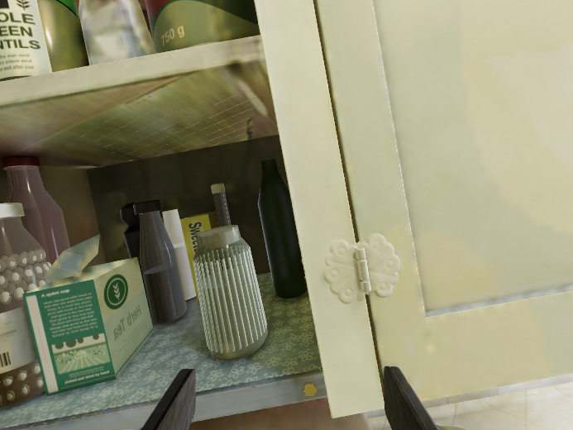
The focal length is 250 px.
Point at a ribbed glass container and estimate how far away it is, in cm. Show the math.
Pixel: (237, 301)
Opposite edges: (218, 248), (242, 358)
Size in the image = √((242 − 218)² + (358 − 248)²) = 113 px
True size ≈ 11.6 cm
Depth = focal length × true size ÷ size in the image = 250 × 11.6 ÷ 113 = 25.7 cm
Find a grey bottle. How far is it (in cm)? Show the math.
Pixel: (154, 267)
Opposite edges: (146, 201), (170, 321)
Size in the image = √((170 − 146)² + (321 − 201)²) = 122 px
True size ≈ 18.4 cm
Depth = focal length × true size ÷ size in the image = 250 × 18.4 ÷ 122 = 37.7 cm
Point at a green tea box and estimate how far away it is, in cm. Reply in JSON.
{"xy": [83, 308], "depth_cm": 25.6}
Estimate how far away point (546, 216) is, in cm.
20.0
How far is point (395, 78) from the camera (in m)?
0.195
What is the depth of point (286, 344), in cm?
26.6
